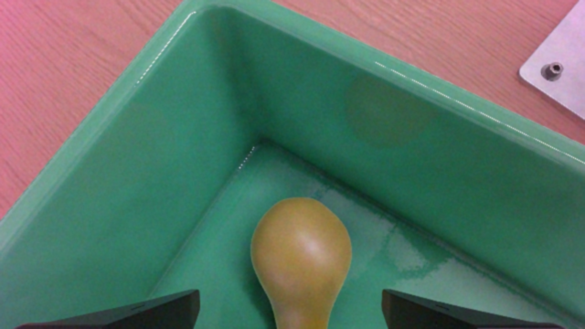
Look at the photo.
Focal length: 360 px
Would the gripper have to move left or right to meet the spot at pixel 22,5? left
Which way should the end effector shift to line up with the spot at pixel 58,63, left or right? left
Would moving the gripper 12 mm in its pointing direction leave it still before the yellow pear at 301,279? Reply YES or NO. YES.
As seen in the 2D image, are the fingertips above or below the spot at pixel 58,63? Below.
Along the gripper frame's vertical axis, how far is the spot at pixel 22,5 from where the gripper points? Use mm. up: 186
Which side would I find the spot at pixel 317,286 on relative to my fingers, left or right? right
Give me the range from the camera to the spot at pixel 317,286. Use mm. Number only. 198
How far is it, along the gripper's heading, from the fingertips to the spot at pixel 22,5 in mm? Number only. 199
